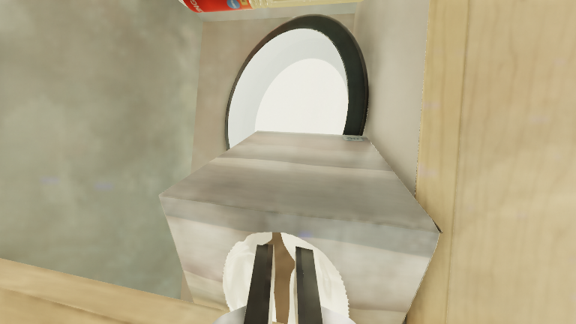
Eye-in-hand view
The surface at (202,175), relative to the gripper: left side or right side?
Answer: The surface at (202,175)? left.
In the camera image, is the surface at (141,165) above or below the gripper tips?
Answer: The surface at (141,165) appears above the gripper tips in the camera image.
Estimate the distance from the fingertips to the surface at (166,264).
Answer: Looks like 39.9 cm.
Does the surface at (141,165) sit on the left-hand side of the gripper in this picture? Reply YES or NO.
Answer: YES
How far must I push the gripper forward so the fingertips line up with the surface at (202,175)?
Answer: Close to 2.7 cm.
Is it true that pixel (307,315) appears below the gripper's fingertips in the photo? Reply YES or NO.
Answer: YES.
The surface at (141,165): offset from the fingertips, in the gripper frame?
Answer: Move 23.7 cm to the left, 4.5 cm down and 20.9 cm forward.
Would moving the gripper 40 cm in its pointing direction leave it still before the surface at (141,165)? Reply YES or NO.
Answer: NO
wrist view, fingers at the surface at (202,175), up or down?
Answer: Up, in the camera frame.
